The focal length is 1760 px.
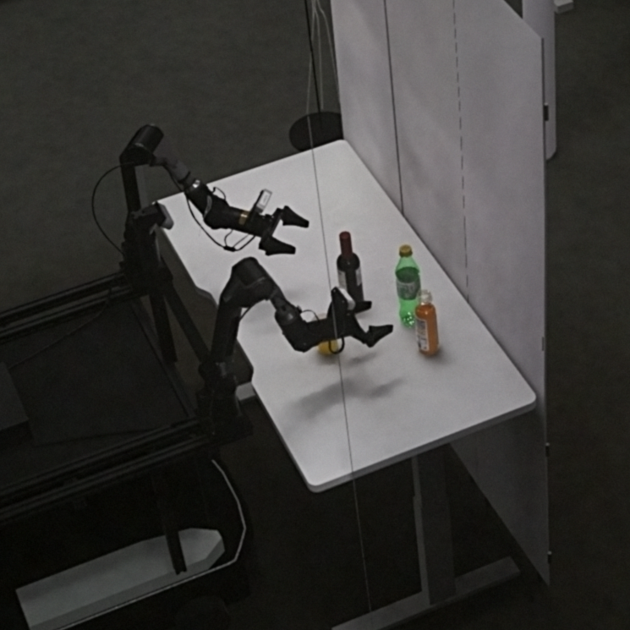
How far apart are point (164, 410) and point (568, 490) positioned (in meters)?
1.298

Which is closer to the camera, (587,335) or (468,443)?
(468,443)

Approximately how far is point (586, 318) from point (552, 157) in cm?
82.7

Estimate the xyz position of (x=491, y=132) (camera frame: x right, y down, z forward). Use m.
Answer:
(0.398, -0.412, 3.960)

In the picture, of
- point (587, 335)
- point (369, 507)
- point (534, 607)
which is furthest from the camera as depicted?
point (587, 335)

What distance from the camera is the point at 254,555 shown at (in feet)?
15.709

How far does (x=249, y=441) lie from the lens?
527.9cm

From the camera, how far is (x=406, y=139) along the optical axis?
4564 millimetres

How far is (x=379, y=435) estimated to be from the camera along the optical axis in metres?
4.212

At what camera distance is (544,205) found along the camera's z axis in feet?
12.497

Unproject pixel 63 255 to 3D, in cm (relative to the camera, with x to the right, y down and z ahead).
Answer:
(-85.5, -20.1, 600.6)

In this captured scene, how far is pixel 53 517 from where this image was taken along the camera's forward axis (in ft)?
14.853

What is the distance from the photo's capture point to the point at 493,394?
4274 millimetres

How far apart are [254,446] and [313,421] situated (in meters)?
1.018

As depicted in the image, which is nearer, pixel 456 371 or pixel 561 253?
pixel 456 371

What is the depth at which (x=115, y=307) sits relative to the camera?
466.1cm

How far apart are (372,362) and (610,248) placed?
161.8 cm
